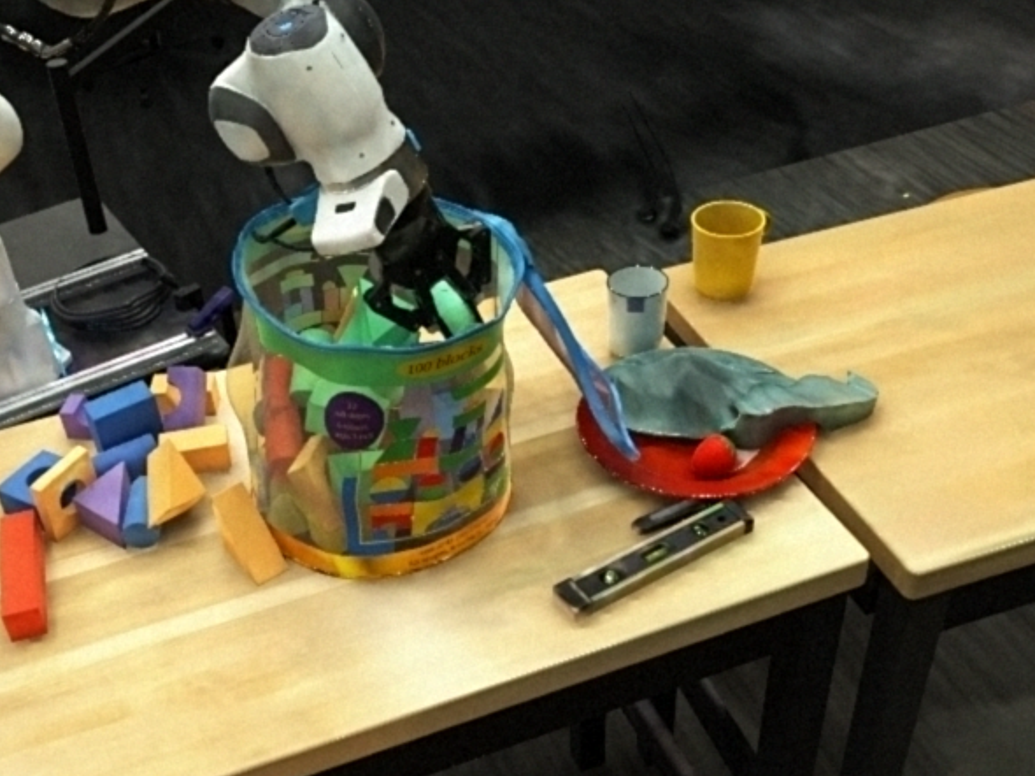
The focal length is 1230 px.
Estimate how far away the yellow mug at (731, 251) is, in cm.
158.7
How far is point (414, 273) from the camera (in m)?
1.136
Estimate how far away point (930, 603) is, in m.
1.246
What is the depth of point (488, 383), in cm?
114.6
